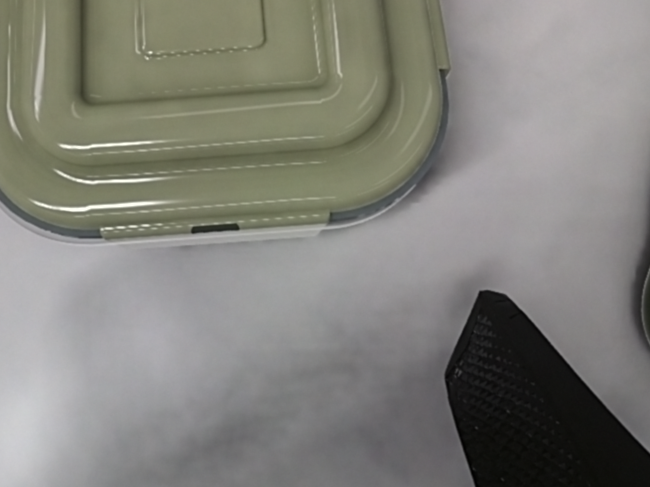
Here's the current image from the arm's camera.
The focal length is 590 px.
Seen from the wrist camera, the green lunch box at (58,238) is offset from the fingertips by 26 mm to the left.
